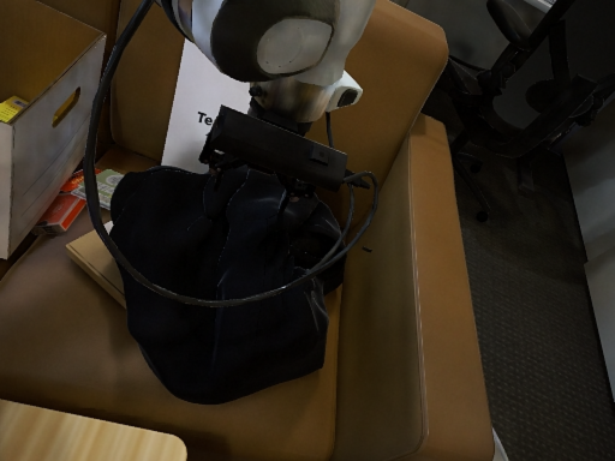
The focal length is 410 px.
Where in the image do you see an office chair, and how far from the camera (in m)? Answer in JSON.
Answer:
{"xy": [512, 93], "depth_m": 1.479}

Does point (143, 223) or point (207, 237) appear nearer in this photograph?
point (143, 223)

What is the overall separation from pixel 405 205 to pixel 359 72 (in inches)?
10.48

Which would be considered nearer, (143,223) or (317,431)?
(143,223)

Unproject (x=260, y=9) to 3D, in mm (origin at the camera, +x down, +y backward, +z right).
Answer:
(-149, -276, -32)

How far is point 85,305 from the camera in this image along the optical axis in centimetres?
62.4

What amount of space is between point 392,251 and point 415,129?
11.58 inches

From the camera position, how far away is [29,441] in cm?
30.1

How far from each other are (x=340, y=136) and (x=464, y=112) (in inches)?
46.30

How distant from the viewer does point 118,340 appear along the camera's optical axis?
61.5cm

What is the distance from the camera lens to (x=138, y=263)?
56.9 cm

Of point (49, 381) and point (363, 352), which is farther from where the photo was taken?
point (363, 352)

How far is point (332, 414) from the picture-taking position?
690 mm

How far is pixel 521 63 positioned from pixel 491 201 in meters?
0.899

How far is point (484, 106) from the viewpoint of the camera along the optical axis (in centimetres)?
150.2

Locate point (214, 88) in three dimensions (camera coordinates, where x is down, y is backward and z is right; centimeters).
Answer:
(-26.0, -74.8, -17.0)

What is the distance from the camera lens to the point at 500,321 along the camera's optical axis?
5.352 feet

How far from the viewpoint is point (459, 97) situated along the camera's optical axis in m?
1.572
